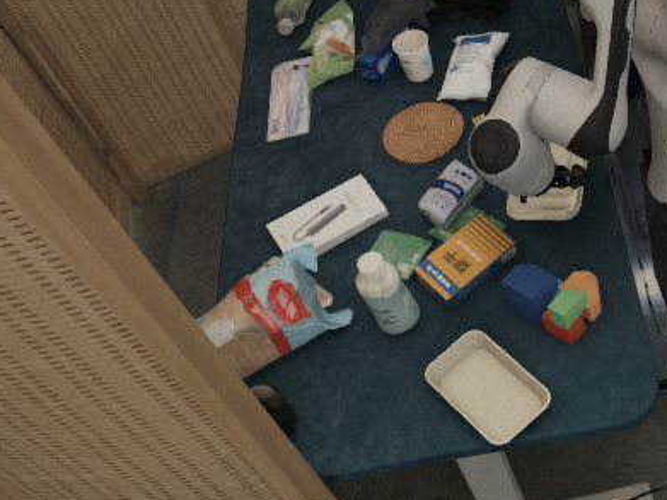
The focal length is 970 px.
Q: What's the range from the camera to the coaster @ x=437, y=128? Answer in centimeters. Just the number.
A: 182
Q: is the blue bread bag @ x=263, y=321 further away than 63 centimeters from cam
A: Yes
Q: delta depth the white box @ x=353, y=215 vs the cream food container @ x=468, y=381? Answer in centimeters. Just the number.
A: 26
